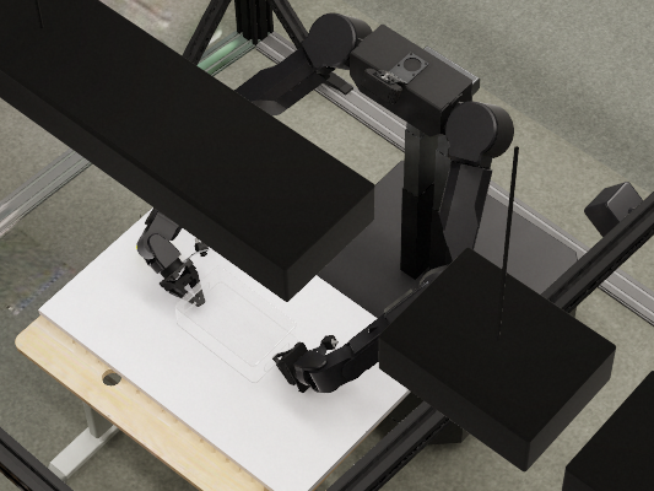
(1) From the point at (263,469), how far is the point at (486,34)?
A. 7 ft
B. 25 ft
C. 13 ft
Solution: A. 7 ft
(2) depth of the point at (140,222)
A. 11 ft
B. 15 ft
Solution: B. 15 ft
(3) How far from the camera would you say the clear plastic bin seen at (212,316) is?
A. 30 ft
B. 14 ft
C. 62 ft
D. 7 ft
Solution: B. 14 ft
